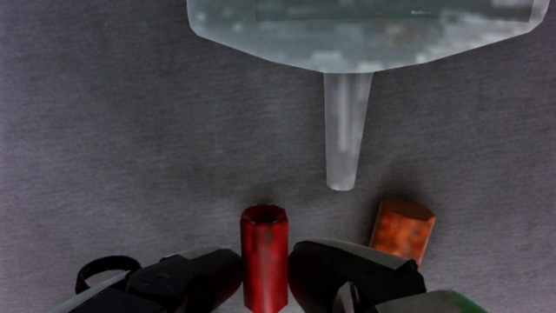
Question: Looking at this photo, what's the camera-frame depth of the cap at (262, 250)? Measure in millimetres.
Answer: 108 mm

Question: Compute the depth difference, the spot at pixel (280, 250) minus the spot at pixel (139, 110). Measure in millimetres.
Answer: -22 mm

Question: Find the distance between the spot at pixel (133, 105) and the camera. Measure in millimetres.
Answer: 132 mm

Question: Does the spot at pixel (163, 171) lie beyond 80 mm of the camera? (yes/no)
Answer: yes

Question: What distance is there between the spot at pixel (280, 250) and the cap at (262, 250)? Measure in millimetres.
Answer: 7 mm

